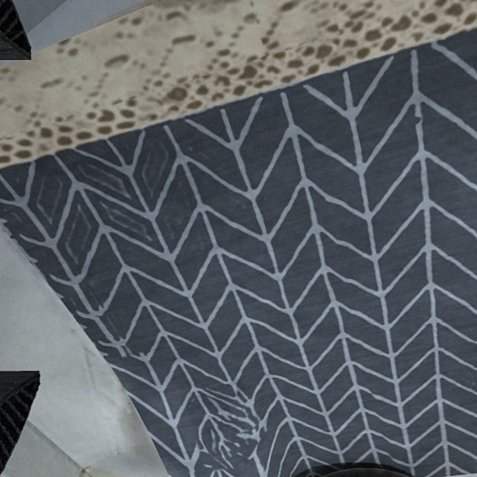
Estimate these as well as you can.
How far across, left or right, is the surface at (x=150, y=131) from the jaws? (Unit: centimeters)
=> right: 3.7
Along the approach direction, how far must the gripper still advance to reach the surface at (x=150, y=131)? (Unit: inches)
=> 1.7
